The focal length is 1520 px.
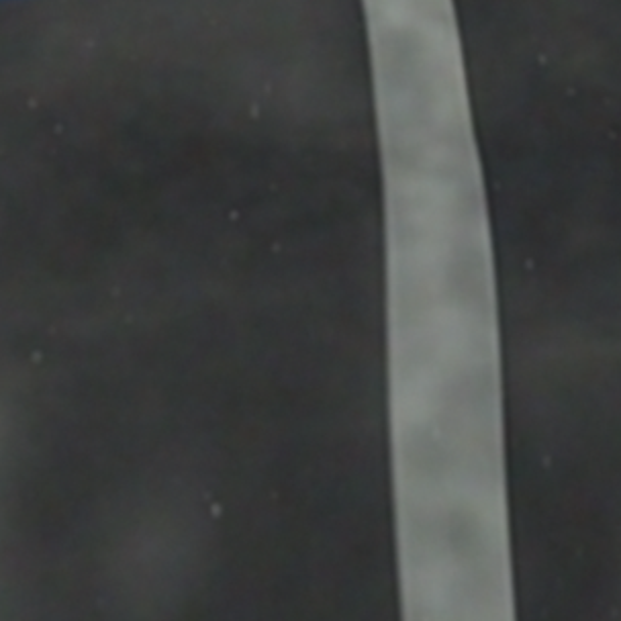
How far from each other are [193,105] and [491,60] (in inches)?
0.80

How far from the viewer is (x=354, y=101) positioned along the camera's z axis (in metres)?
0.100

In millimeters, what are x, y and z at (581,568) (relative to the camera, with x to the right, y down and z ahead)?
(15, 14, 84)

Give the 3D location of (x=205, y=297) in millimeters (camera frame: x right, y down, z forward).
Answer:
(-6, -1, 88)

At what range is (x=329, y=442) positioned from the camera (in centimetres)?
8.6

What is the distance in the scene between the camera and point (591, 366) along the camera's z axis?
0.280ft

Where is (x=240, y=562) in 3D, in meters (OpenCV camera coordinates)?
(-0.004, 0.014, 0.085)

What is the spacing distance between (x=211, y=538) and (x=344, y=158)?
0.090ft

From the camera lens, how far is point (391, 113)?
0.327ft

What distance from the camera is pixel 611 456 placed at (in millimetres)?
85

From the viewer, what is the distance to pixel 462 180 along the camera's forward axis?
9.4 centimetres

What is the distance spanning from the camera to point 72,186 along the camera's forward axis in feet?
0.315

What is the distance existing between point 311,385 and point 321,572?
10 mm

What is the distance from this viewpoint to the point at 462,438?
0.085 metres

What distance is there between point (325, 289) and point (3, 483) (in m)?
0.021

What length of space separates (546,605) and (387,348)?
0.017 m

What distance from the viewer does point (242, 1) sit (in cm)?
10.5
